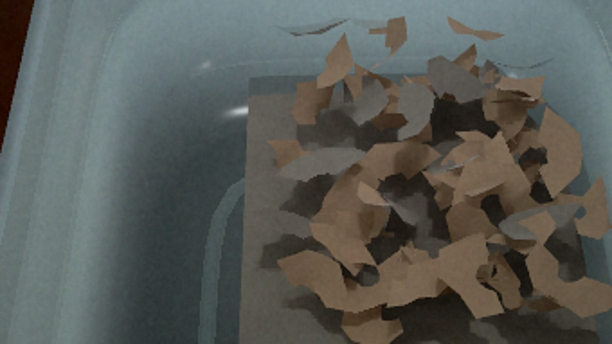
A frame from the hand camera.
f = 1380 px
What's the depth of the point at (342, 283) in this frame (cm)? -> 11.0 cm
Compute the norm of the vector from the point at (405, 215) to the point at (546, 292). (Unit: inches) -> 0.6 in
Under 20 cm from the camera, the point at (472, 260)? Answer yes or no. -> Yes
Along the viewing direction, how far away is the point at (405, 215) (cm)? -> 11.7 cm
